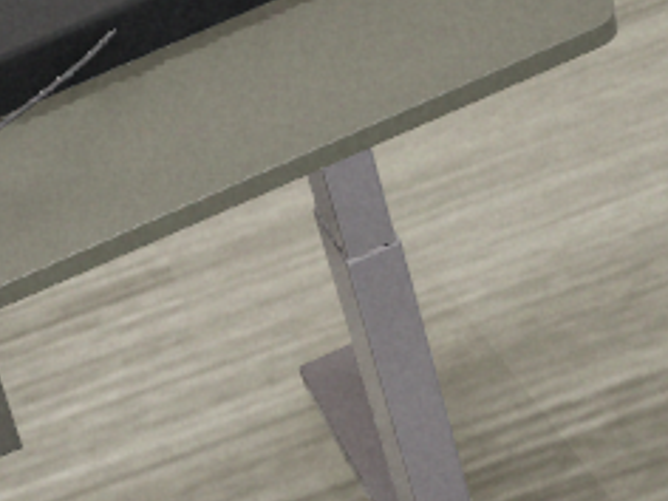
Range to the surface at (165,202)? 5.6 feet.
When you look at this picture and think about how far things are from the camera, which would you say is nearer, the surface at (343,281) or the surface at (208,128)? The surface at (208,128).
Need depth of the surface at (301,134) from the camera. 5.6 feet.
How far is the surface at (165,202) located from the surface at (106,46)? 0.5 feet.
